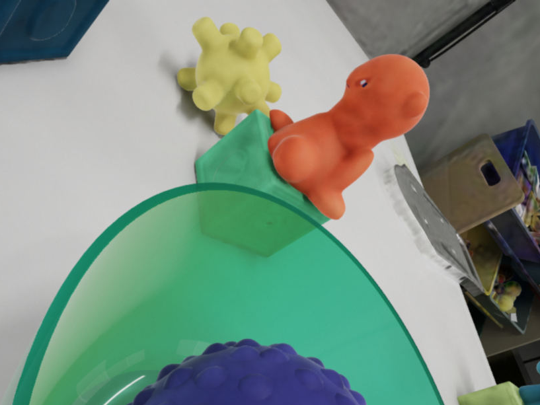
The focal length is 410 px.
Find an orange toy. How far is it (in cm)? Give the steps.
Pixel: (334, 156)
Opposite edges: (289, 184), (394, 54)
Size in the image = sqrt((394 - 289)^2 + (184 - 54)^2) = 167 px
Real size ≈ 7.8 cm
Distance = focal length * real size / size in the image = 410 * 7.8 / 167 = 19.1 cm
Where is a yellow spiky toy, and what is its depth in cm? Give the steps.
Pixel: (225, 55)
Opposite edges: (215, 131), (245, 27)
Size in the image = sqrt((245 - 215)^2 + (131 - 27)^2) = 108 px
Real size ≈ 6.9 cm
Distance = focal length * real size / size in the image = 410 * 6.9 / 108 = 26.2 cm
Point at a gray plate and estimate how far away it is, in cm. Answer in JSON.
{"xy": [410, 199], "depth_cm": 59.6}
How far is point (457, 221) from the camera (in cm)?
113.6
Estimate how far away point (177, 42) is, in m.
0.31
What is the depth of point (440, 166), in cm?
127.1
